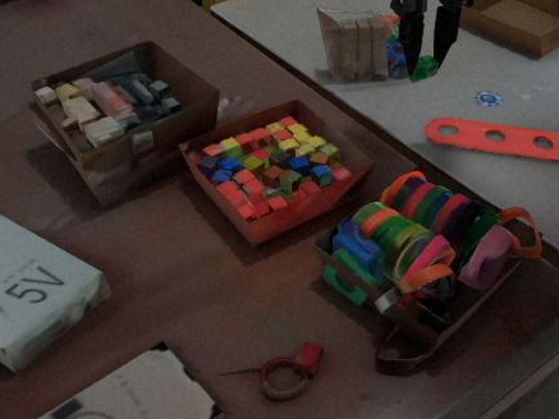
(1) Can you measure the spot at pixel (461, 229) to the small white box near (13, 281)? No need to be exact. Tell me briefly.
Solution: Looks like 34 cm.
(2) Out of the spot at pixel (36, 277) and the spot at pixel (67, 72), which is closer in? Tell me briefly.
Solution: Closer: the spot at pixel (36, 277)
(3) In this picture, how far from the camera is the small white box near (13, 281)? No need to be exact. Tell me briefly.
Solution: Estimated at 51 cm.
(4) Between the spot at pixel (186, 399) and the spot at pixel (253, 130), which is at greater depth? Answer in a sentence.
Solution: The spot at pixel (253, 130) is the more distant one.
